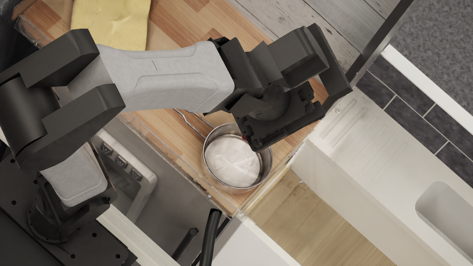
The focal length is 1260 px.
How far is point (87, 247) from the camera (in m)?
1.575
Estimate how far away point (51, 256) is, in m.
1.580
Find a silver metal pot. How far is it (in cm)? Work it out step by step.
Position in the image: (234, 159)
Endpoints: (202, 168), (234, 122)
Span in the image = √((234 − 202)² + (168 − 122)²) = 56 px
Physical span ≈ 7.7 cm
Distance from the camera = focal length × physical span / span in the image = 1260 × 7.7 / 56 = 173.2 cm
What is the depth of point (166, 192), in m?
1.814
